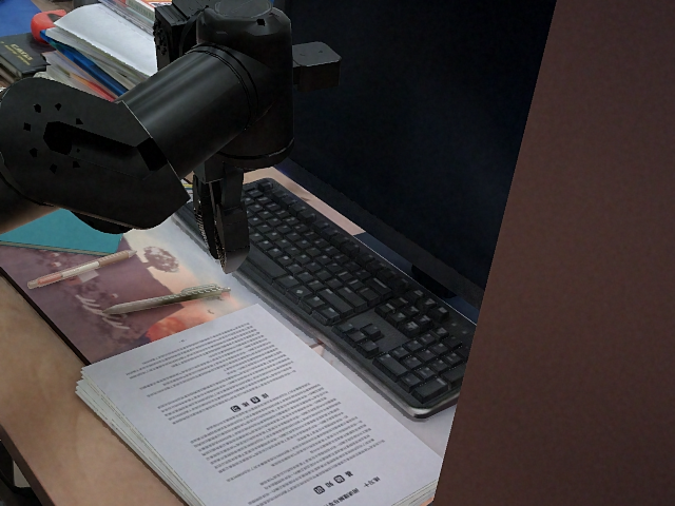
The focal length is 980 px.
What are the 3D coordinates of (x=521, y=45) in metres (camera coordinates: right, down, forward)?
(0.170, -0.192, 0.905)

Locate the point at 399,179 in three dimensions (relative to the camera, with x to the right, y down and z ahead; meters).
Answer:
(0.068, -0.081, 1.075)

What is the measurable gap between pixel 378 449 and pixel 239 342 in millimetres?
197

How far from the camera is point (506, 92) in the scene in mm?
931

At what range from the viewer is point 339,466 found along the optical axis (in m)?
0.874

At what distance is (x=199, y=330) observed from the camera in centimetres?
101.6

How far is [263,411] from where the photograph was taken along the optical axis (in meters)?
0.923

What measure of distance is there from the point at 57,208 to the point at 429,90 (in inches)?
20.36

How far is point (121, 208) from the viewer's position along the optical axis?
1.960 feet

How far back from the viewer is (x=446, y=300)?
44.48 inches

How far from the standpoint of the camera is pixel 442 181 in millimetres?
1026

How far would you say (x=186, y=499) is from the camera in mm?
830

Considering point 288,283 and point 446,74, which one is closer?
point 446,74

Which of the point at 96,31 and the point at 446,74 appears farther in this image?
the point at 96,31

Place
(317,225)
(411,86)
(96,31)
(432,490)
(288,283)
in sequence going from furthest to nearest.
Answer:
(96,31) > (317,225) > (288,283) > (411,86) > (432,490)

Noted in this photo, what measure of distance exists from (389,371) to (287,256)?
0.220m

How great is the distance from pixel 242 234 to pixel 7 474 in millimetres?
694
